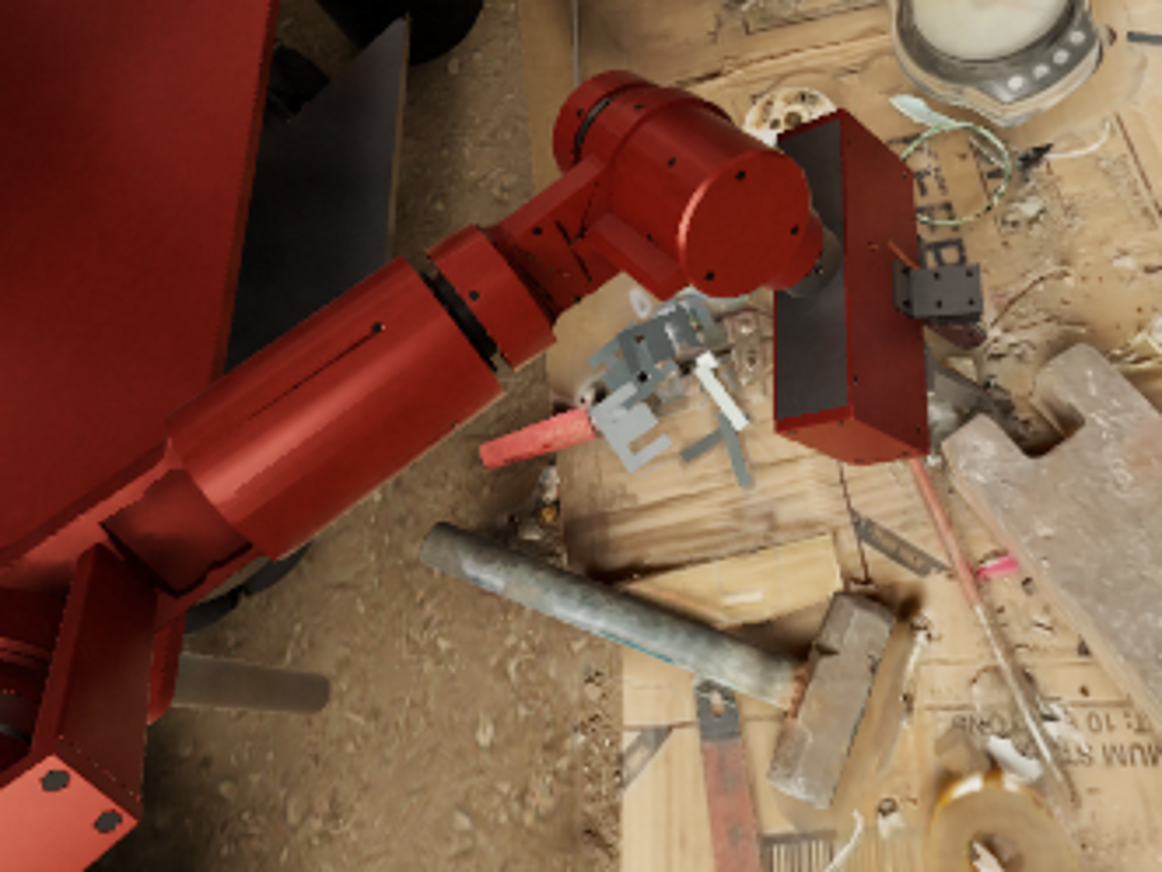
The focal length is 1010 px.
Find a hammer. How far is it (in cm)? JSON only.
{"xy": [845, 670], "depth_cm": 54.0}
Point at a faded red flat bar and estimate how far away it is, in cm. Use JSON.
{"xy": [729, 807], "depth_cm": 55.4}
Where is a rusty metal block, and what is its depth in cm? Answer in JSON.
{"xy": [1139, 516], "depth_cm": 52.8}
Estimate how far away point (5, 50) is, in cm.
52.8
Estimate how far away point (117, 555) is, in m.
0.309
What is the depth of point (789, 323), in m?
0.482
